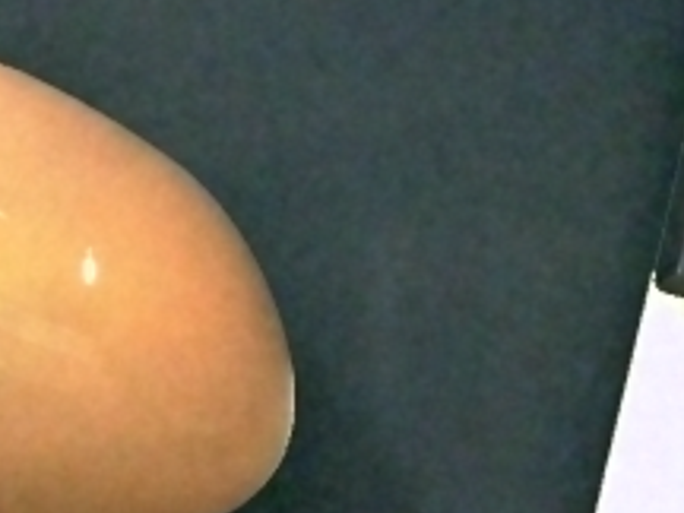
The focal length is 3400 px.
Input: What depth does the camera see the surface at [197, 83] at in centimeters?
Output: 36.3
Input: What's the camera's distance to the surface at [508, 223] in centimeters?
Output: 36.0
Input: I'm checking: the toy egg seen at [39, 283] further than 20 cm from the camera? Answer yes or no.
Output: yes
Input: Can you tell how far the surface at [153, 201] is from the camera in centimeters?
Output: 31.1
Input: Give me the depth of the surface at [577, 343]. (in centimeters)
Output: 35.5
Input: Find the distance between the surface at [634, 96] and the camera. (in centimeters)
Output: 37.0
